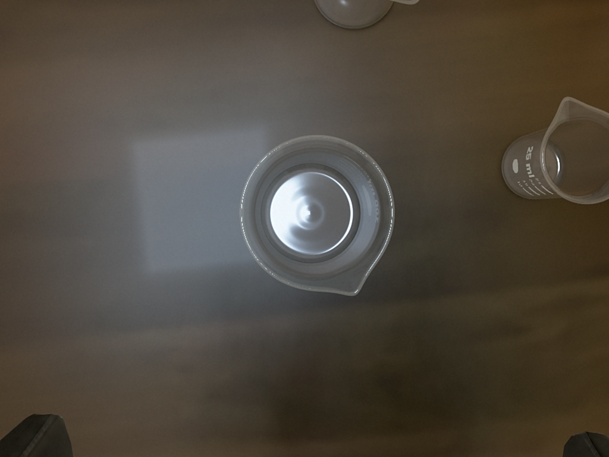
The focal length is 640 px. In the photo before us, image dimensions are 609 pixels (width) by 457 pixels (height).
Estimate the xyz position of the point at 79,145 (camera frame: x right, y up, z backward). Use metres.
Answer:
(-0.109, 0.040, -0.310)

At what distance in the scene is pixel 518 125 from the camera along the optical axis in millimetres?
316

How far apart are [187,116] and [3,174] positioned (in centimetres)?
9.3

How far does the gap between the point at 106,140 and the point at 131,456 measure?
15.5 centimetres

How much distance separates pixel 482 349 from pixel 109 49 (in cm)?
23.5

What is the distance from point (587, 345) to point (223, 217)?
19.2 centimetres

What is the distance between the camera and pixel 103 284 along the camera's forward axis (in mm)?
312

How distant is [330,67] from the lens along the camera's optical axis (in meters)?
0.313

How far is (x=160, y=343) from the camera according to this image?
1.028ft

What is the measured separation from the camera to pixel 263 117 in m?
0.312

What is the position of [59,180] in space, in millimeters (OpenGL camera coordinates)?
(-119, 23, -310)

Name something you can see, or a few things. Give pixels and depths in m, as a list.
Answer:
- smallest clear glass beaker (561, 152): 0.313 m

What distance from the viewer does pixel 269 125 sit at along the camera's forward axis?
1.026ft

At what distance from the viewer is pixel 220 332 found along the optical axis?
314mm

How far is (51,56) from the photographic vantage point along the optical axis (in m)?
0.309
